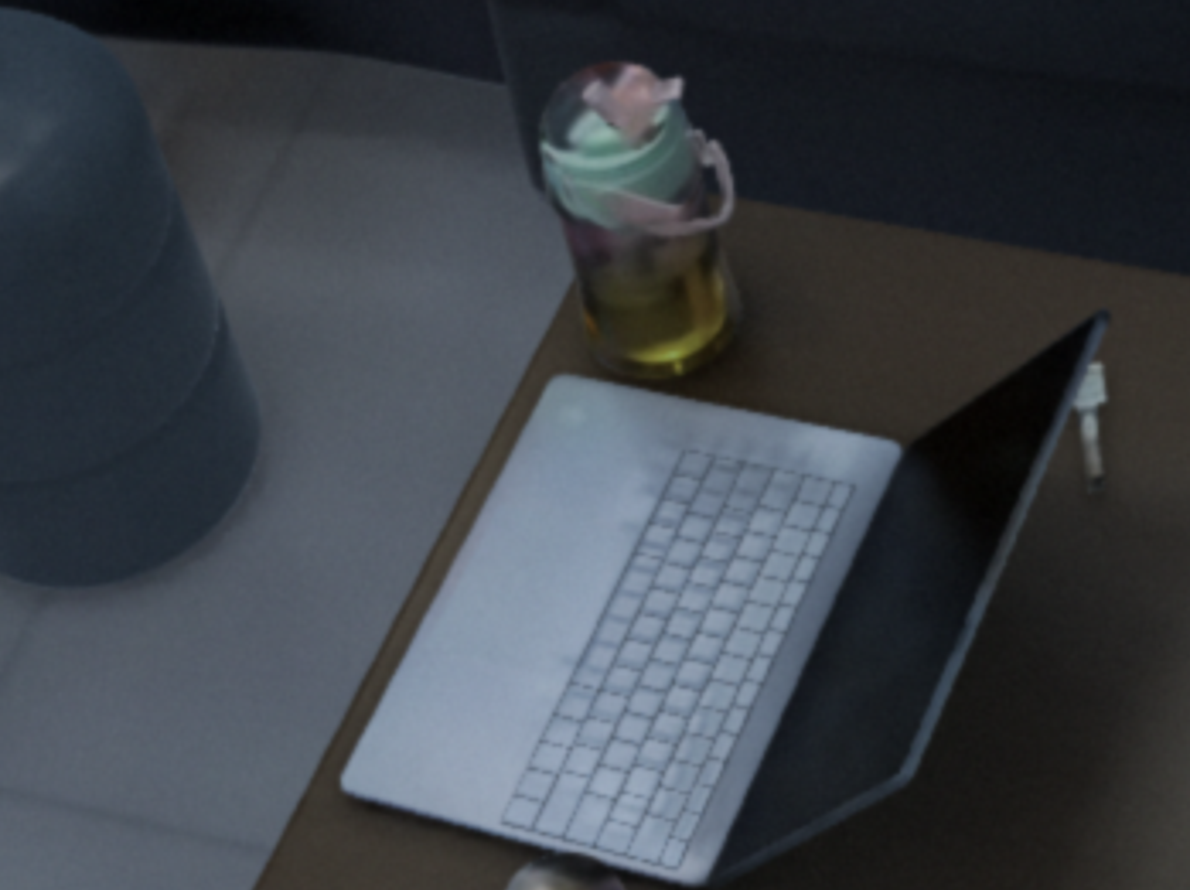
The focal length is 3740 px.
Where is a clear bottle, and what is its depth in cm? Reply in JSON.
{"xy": [635, 243], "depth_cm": 224.9}
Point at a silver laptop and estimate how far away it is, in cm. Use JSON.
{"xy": [680, 653], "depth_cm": 217.8}
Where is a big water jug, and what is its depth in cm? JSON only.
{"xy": [59, 271], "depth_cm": 266.6}
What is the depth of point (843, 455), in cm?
224.3
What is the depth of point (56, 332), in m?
2.702
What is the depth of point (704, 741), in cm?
213.3
